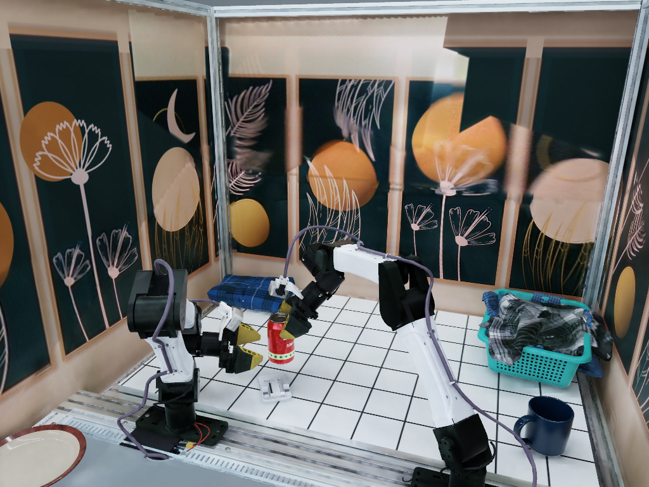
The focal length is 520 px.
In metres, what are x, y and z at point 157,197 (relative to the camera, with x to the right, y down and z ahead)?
(-0.483, -0.133, 1.496)

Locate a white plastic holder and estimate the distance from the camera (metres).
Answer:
(274, 387), 1.259 metres

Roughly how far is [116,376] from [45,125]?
0.69 meters

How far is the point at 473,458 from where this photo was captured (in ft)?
3.10

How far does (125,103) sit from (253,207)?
0.60m

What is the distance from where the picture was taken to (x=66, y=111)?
1.15 m

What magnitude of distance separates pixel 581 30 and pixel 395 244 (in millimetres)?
789

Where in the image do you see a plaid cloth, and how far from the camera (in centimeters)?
[506,338], 129.7 centimeters

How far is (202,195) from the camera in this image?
5.677 ft

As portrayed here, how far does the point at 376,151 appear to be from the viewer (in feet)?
5.32

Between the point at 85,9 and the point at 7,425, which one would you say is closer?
the point at 7,425

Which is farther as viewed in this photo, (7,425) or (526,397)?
(526,397)

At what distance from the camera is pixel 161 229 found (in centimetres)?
153.1

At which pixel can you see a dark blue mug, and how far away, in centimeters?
(554, 413), 111.9 centimeters

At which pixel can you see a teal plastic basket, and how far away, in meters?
(566, 373), 1.276 meters

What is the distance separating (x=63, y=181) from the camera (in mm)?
1159

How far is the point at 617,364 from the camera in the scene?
125.7 centimetres

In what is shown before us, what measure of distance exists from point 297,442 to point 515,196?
0.94 metres

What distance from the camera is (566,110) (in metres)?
1.42

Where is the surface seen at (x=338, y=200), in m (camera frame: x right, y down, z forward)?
(0.047, -0.141, 1.711)
